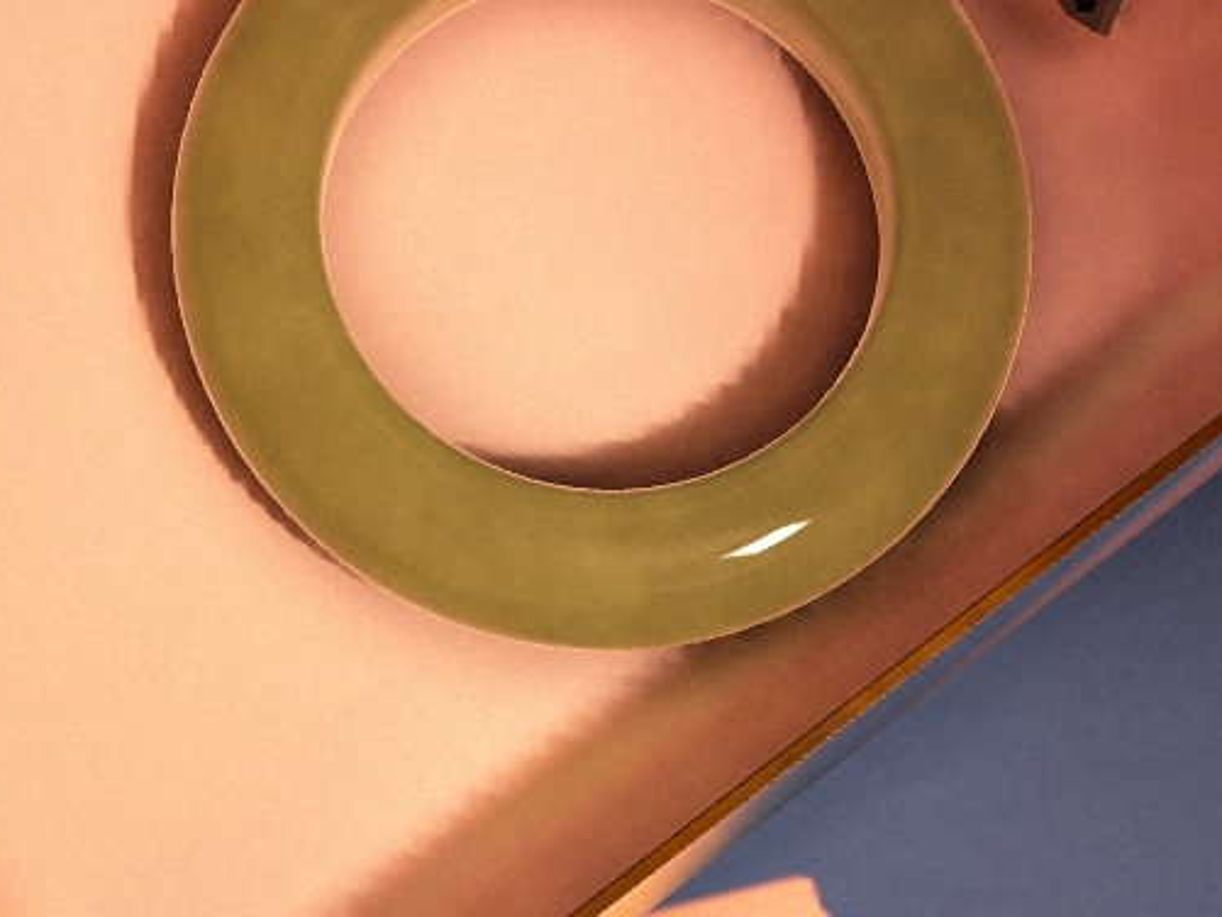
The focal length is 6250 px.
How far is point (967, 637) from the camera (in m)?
0.587
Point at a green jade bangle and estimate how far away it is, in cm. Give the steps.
Pixel: (267, 203)
Edges: (178, 296), (1026, 296)
Span in the image = 1026 - 178 = 848 px
Actual span: about 8.2 cm
Depth = focal length * actual span / span in the image = 6250 * 8.2 / 848 = 60.4 cm
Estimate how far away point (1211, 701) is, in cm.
61.2
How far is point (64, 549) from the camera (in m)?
0.608
